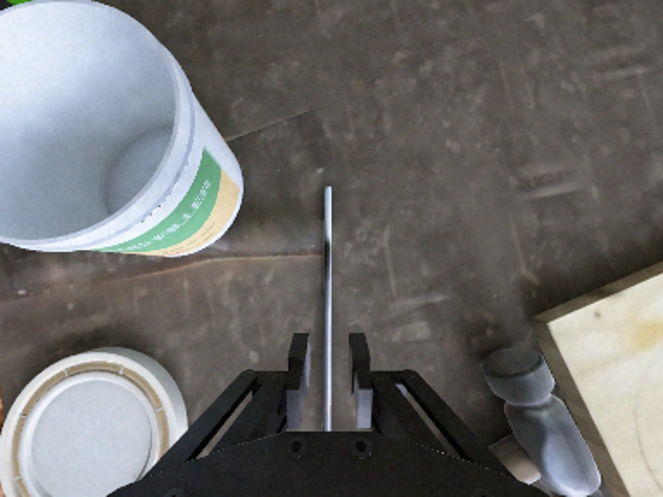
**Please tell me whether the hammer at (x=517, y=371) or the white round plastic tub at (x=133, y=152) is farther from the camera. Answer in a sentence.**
That would be the white round plastic tub.

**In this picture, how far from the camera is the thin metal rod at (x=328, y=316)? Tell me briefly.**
About 18.0 cm from the camera.

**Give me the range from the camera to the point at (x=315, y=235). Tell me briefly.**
19.2 cm, roughly.

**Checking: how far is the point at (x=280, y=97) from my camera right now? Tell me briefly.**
Looks like 20.4 cm.

